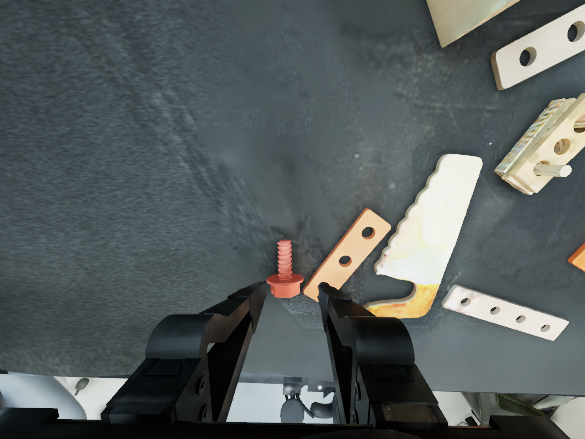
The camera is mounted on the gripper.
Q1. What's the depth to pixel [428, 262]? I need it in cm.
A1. 20.2

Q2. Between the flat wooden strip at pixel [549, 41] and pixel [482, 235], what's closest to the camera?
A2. flat wooden strip at pixel [549, 41]

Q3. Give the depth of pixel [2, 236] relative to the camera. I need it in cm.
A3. 21.1

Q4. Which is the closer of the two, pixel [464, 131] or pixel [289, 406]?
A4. pixel [464, 131]

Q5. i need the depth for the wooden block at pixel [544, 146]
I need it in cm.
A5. 15.3

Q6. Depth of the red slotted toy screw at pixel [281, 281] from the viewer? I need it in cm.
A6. 18.9

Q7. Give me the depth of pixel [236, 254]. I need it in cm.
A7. 21.2

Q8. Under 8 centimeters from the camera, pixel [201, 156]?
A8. No

